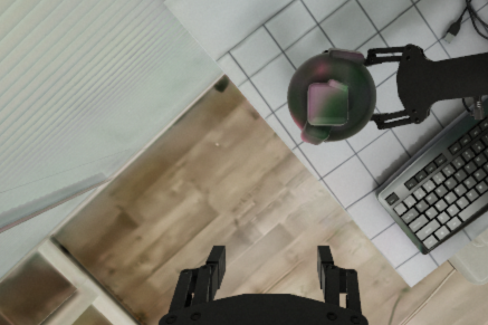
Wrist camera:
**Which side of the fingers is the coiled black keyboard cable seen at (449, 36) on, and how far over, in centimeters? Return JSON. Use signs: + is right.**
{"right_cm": 26.3}

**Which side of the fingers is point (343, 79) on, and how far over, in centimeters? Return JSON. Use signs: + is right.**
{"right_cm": 6.3}

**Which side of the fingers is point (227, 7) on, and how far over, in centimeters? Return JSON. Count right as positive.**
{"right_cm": -8.2}

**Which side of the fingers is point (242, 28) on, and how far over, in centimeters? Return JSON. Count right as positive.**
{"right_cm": -5.8}

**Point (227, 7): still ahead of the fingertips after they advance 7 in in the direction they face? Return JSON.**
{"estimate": true}

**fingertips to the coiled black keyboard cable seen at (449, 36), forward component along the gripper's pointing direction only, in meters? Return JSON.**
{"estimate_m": 0.278}

